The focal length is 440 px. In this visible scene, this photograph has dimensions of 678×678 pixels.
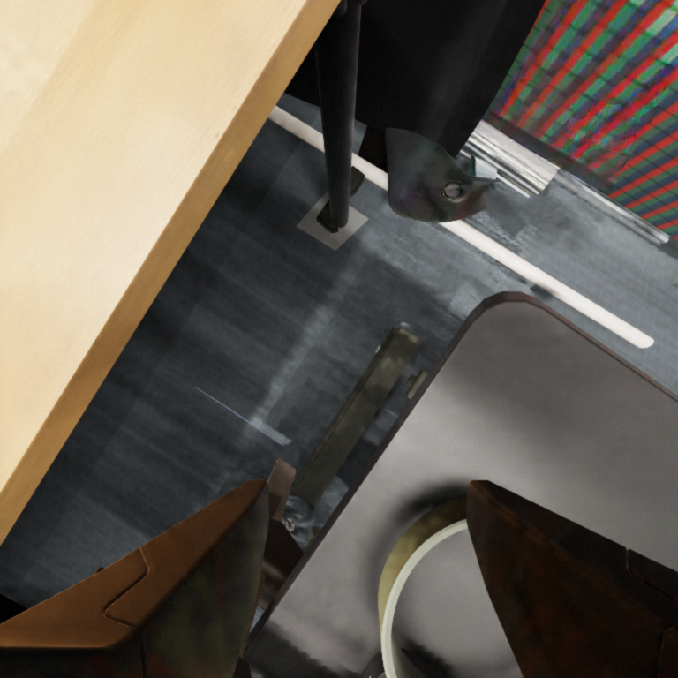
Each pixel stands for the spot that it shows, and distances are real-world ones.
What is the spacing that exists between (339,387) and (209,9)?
2.951 feet

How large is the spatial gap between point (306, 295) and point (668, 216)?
73.9 cm

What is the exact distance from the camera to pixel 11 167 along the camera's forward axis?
16.6 centimetres

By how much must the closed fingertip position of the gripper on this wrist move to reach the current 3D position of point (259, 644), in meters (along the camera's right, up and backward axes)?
(-0.040, -0.093, -0.088)

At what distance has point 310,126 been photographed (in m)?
1.016

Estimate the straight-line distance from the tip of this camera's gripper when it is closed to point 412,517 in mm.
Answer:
98

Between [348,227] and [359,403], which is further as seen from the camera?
[348,227]

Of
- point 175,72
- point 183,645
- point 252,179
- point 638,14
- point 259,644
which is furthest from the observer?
point 252,179

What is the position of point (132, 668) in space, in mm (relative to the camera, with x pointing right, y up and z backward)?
(-20, -33, -43)

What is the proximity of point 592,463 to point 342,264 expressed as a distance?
0.876 metres

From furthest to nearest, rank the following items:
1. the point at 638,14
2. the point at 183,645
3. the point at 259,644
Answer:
the point at 638,14, the point at 259,644, the point at 183,645

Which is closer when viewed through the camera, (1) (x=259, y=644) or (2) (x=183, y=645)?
(2) (x=183, y=645)

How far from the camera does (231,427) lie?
1034 mm

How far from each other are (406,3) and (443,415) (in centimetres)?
63.7

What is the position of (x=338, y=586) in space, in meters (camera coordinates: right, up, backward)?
(0.000, -0.104, -0.185)

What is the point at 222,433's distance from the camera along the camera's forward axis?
1.034m

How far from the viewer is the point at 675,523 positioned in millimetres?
183

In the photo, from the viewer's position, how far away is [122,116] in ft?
0.543

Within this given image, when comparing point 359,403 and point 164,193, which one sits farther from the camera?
point 359,403

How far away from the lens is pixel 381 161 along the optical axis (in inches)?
39.26

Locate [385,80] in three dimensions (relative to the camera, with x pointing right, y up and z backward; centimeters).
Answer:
(8.5, 47.6, -80.7)

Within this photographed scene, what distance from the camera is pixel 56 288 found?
6.58 inches

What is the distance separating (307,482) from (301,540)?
20.4 centimetres

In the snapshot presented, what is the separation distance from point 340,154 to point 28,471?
0.528 m

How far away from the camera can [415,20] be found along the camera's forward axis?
62.3cm

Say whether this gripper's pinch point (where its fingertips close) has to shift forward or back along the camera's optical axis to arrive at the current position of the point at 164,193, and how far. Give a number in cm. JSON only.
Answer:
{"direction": "forward", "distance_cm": 6.9}

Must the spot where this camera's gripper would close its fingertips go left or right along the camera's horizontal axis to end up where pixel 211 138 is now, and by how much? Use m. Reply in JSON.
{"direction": "left", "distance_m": 0.055}
